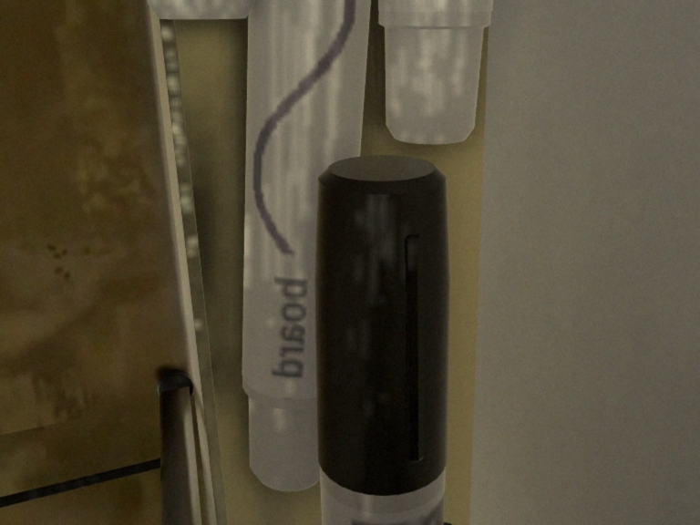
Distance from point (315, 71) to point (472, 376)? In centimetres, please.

7.8

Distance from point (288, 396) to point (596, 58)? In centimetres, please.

6.9

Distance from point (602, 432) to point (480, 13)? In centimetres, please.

6.8

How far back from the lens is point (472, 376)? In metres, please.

0.152

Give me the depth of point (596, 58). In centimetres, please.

10.3

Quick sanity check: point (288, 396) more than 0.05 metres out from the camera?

Yes.

